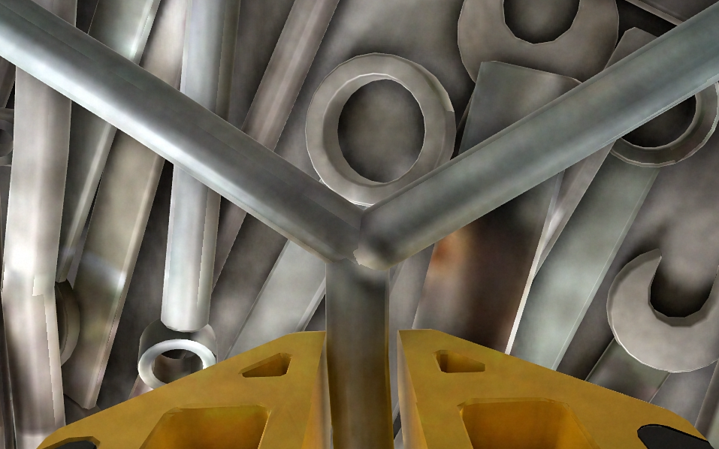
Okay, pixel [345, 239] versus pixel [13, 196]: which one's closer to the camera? Comparing pixel [345, 239] and pixel [13, 196], the smaller distance from the camera belongs to pixel [345, 239].
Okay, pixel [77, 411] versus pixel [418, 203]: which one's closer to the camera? Comparing pixel [77, 411] and pixel [418, 203], the smaller distance from the camera belongs to pixel [418, 203].
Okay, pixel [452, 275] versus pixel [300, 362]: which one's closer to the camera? Comparing pixel [452, 275] and pixel [300, 362], the smaller distance from the camera belongs to pixel [300, 362].
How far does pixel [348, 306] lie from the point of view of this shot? Judging by eye, pixel [348, 306] is 8.3 centimeters from the camera.
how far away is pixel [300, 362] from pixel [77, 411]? The Euclidean distance from pixel [77, 411] to pixel [300, 362] measures 6.4 centimeters.
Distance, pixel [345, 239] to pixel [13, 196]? Measured point to point, pixel [345, 239] and pixel [13, 196] are 5.9 centimeters apart.
